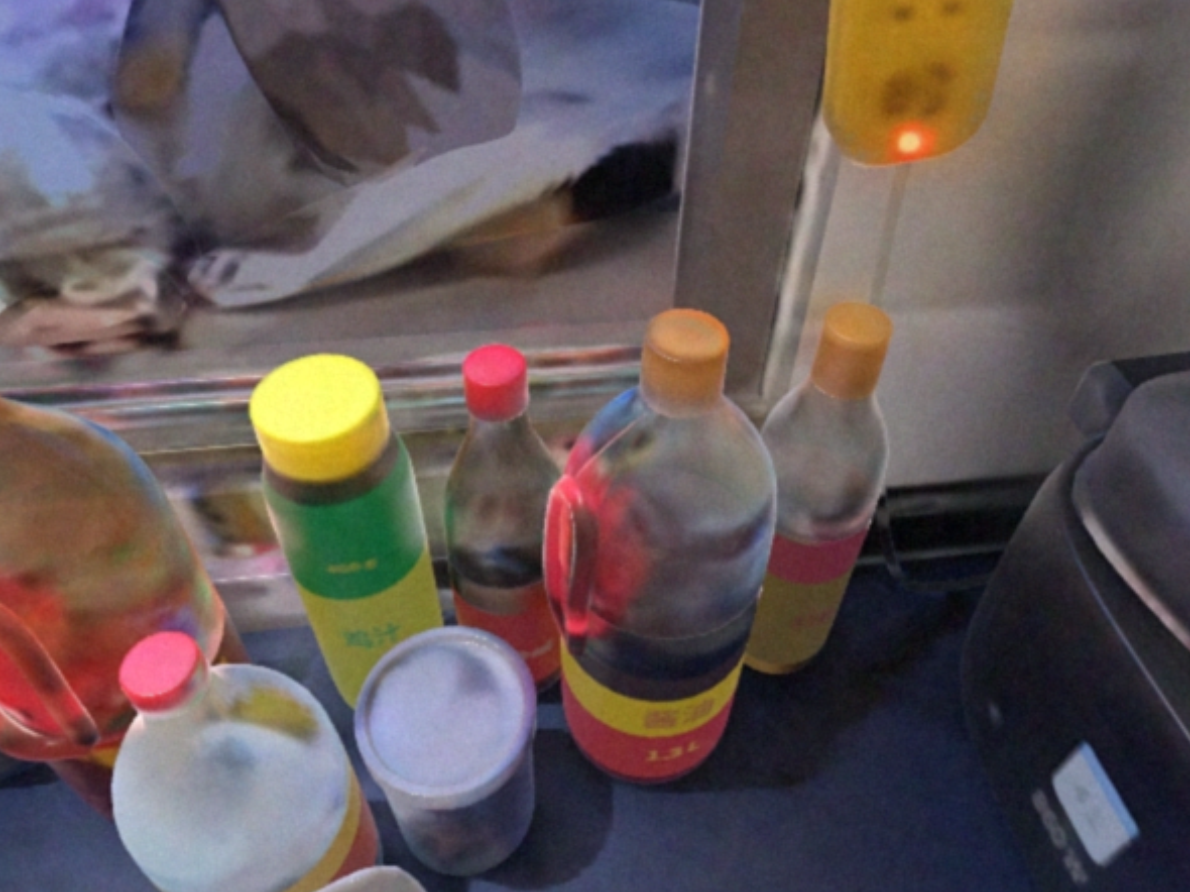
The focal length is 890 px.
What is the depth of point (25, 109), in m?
0.589
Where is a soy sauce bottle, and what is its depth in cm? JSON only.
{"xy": [624, 592], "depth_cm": 36.1}
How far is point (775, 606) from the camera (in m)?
0.486
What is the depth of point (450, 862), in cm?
44.1
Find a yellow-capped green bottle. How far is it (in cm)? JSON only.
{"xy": [337, 549], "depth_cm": 39.1}
